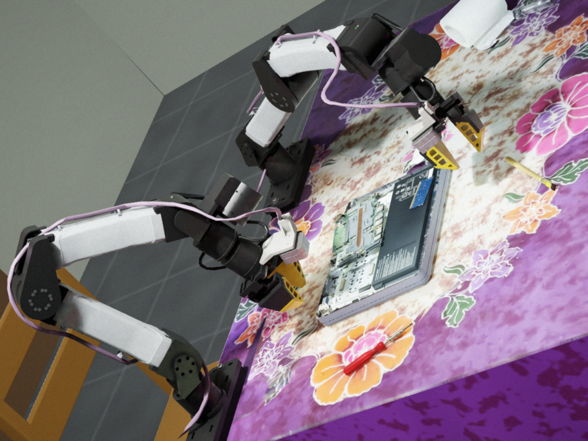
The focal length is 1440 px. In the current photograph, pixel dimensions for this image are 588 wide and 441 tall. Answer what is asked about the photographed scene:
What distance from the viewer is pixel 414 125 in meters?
2.245

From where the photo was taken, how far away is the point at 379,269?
2.310 metres

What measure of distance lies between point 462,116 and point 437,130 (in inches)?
2.46

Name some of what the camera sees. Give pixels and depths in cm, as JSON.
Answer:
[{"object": "silver heatsink", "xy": [363, 238], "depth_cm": 240.0}, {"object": "yellow stick", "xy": [517, 165], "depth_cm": 230.1}, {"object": "white paper towel roll", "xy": [480, 34], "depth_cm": 272.3}, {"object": "blue ram module", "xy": [425, 183], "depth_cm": 240.9}, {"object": "green motherboard", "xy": [342, 242], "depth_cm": 245.3}, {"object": "red screwdriver", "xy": [354, 366], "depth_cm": 219.7}]

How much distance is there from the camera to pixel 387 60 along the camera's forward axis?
90.46 inches

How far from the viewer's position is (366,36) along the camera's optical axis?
2.268m

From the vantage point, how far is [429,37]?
2.220m

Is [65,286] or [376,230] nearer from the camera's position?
[65,286]

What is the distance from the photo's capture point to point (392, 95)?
2.806 metres

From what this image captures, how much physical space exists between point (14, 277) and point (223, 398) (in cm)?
39.4

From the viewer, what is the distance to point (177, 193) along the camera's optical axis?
2305 mm

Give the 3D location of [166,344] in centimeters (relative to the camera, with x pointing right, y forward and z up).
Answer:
(-20.2, 227.3, -19.5)

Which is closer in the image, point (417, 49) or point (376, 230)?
point (417, 49)

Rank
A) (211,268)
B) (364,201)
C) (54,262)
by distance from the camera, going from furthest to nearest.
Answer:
(364,201), (211,268), (54,262)

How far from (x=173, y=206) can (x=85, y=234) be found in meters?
0.142

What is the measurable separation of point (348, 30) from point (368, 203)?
33.4 cm

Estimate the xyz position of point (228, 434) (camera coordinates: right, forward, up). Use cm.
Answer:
(-10.5, 231.7, -34.4)

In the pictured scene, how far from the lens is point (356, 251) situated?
7.827 feet
